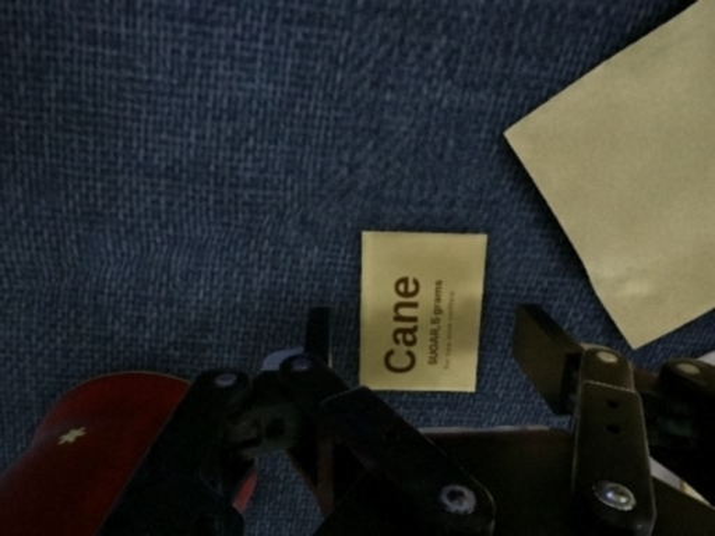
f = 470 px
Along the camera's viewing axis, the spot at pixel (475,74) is fifteen centimetres out.
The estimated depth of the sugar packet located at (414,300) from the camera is eighteen centimetres.
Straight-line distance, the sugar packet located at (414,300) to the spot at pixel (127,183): eleven centimetres.
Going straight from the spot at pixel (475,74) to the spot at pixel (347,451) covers twelve centimetres.
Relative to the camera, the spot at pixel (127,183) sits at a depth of sixteen centimetres.
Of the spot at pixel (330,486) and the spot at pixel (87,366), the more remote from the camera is the spot at pixel (87,366).
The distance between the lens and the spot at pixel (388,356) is eighteen centimetres.
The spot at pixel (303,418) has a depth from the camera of twelve centimetres.
